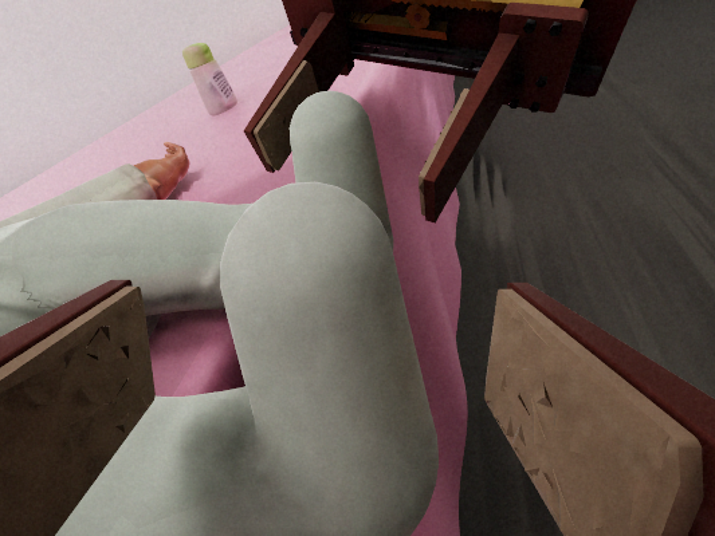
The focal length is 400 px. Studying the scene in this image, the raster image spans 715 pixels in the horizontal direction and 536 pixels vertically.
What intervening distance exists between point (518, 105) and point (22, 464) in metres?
0.180

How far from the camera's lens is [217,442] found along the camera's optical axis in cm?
7.5

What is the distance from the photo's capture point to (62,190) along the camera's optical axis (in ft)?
1.933

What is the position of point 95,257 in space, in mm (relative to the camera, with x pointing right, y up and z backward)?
(-93, 4, -140)

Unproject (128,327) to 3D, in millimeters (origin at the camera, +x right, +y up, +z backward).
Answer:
(-37, -10, -63)

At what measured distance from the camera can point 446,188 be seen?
0.446 ft

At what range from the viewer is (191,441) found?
0.077 meters

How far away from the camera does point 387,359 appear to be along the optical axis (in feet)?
0.202

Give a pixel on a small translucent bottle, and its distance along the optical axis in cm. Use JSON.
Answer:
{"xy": [204, 75], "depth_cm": 59.4}

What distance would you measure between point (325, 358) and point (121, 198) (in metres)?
0.317

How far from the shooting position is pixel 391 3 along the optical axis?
16.7 cm

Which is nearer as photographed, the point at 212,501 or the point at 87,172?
the point at 212,501

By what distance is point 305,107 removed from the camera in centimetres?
12.5

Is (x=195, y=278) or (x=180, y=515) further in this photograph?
(x=195, y=278)

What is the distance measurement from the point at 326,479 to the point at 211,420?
0.029 meters

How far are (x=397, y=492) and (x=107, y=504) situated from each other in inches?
2.15

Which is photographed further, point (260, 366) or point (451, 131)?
point (451, 131)

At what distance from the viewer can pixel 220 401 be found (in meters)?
0.085
